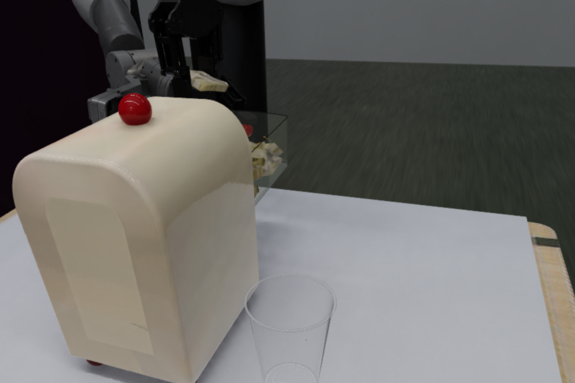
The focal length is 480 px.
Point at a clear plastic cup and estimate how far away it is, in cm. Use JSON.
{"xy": [287, 332], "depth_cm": 33.9}
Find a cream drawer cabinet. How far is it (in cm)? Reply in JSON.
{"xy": [152, 273], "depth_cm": 33.1}
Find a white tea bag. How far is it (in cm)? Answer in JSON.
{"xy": [200, 77], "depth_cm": 47.7}
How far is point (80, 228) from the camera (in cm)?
33.3
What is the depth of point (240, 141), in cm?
40.6
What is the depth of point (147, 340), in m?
0.376
